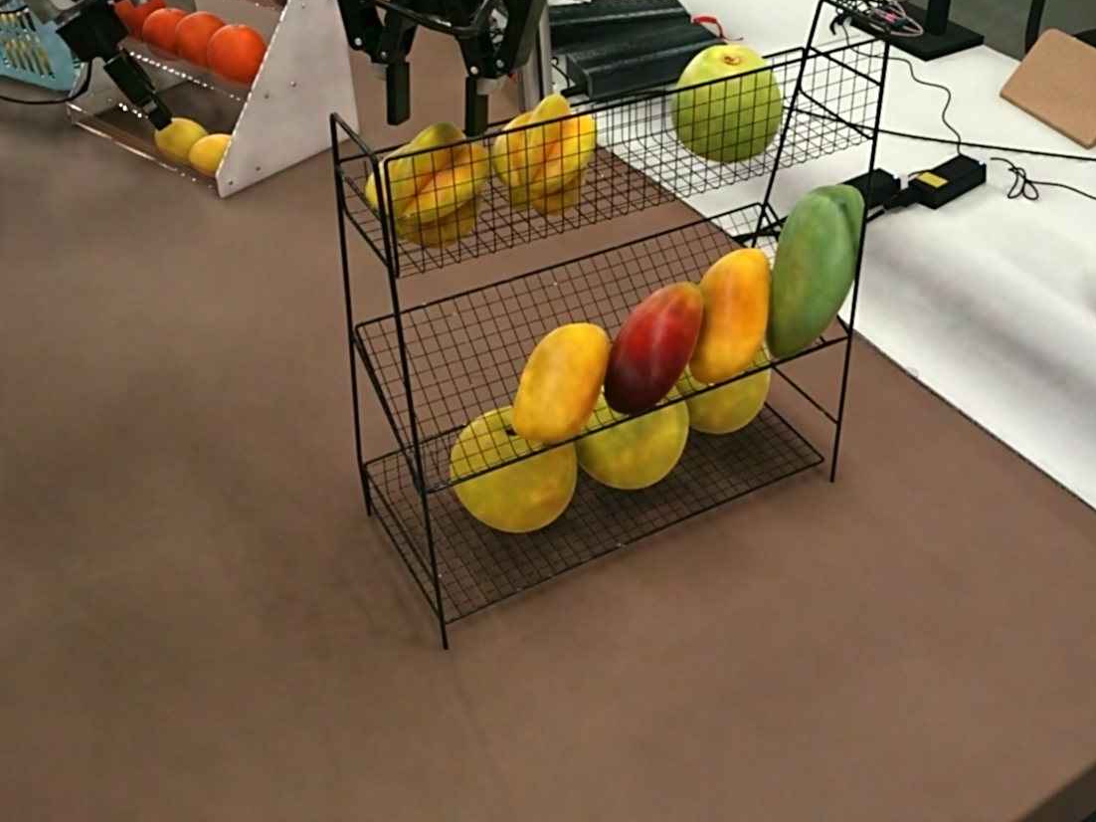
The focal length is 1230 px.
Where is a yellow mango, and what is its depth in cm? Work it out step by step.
Location: (560, 396)
Opposite edges: (544, 442), (579, 323)
Span in the image = sqrt((579 - 544)^2 + (442 - 323)^2) = 124 px
Real span: about 10.3 cm
Distance from the camera = focal length * real span / span in the image = 1230 * 10.3 / 124 = 102.2 cm
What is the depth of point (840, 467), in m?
1.185
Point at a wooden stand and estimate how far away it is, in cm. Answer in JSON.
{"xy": [1071, 71], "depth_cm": 179.5}
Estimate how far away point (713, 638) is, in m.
1.017
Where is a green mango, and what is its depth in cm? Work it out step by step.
Location: (817, 294)
Opposite edges: (802, 351), (826, 185)
Span in the image = sqrt((826 - 802)^2 + (351 - 185)^2) = 168 px
Real span: about 14.0 cm
Distance from the camera = focal length * real span / span in the image = 1230 * 14.0 / 168 = 102.5 cm
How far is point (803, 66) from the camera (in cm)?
100.4
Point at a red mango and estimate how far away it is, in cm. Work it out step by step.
Location: (657, 348)
Opposite edges: (619, 413), (685, 281)
Span in the image = sqrt((685 - 619)^2 + (413 - 281)^2) = 148 px
Real span: about 12.1 cm
Distance from the camera = focal length * real span / span in the image = 1230 * 12.1 / 148 = 100.6 cm
